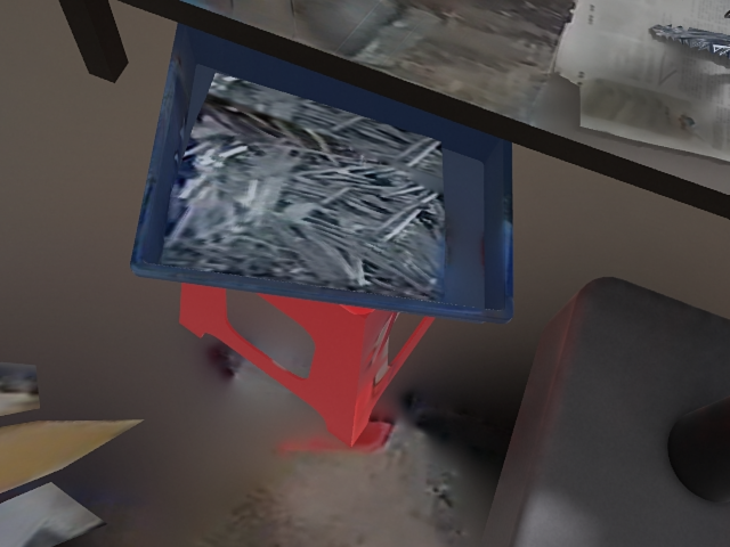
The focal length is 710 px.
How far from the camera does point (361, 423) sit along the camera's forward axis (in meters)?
1.19

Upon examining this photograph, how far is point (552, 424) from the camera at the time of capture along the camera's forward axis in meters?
1.02

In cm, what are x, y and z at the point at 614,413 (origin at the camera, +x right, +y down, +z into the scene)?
(36.3, 20.3, 102.9)

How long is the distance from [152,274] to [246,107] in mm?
272

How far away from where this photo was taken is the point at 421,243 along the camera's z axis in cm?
85.6

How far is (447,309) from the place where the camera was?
0.78 m

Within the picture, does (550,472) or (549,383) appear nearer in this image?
(550,472)

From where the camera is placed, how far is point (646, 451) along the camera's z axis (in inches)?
39.80

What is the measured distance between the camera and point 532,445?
1.04 metres

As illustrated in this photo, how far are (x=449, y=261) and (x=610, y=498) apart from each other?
41.8 centimetres

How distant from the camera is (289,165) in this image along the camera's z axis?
2.888 feet

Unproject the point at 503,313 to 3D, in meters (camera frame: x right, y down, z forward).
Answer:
(0.153, 0.045, 0.780)

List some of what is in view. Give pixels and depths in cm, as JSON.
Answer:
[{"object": "stool", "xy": [351, 332], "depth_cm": 89.5}, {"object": "grey strips", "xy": [365, 186], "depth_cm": 87.9}]

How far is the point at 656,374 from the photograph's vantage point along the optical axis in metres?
1.06

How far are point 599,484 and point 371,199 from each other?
0.51 m

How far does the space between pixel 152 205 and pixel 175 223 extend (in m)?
0.05

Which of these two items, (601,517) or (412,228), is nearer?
(412,228)

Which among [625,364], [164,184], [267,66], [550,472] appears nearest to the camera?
[164,184]
